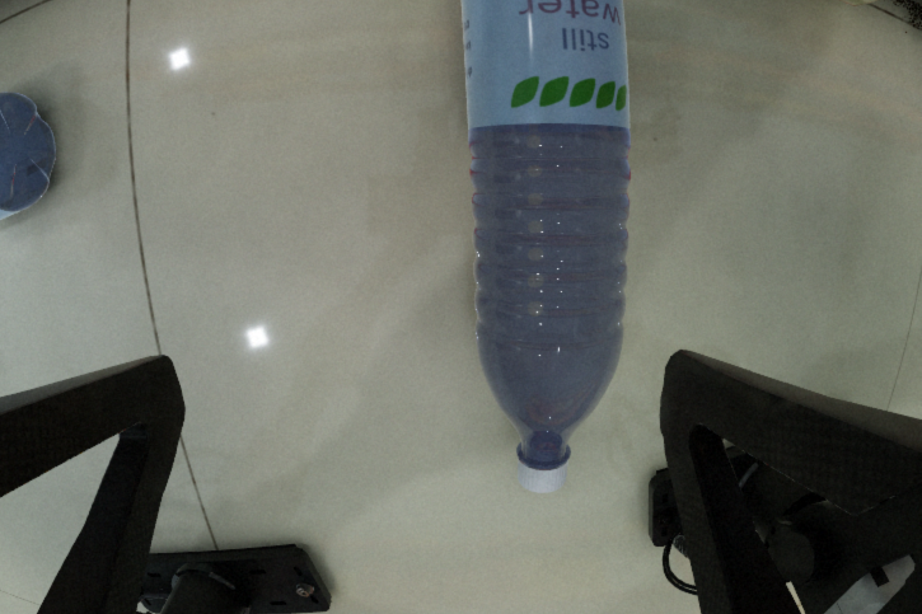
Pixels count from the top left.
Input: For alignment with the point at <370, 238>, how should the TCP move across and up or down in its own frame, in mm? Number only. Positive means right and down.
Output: (-33, +40)
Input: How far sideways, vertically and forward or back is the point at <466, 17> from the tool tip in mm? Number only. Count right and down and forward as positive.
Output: (+18, -79, +168)
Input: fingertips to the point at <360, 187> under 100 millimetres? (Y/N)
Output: N.
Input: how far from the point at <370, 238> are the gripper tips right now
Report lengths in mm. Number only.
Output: 203
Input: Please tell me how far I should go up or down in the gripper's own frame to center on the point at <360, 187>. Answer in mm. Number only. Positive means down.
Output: +12
